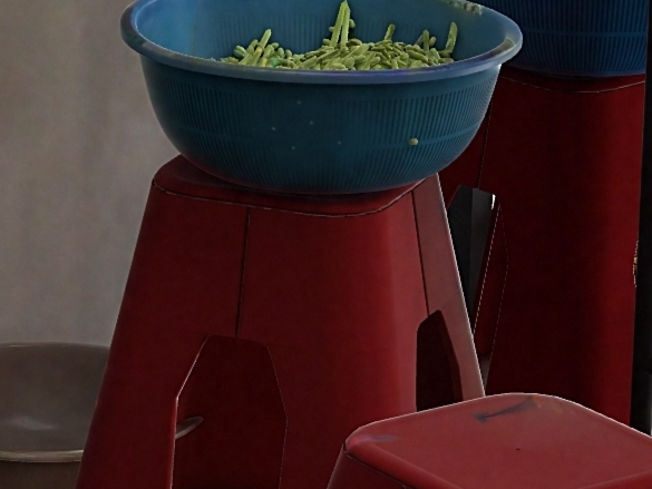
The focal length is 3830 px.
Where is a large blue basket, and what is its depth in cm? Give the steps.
Pixel: (320, 124)
Edge pixels: (146, 86), (494, 86)
Size in the image = 494 - 146 = 348 px
Real size ≈ 36.4 cm
Depth = focal length × real size / size in the image = 3830 × 36.4 / 348 = 400.6 cm
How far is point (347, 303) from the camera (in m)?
3.965
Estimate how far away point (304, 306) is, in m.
3.975
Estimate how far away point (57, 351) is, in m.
4.659
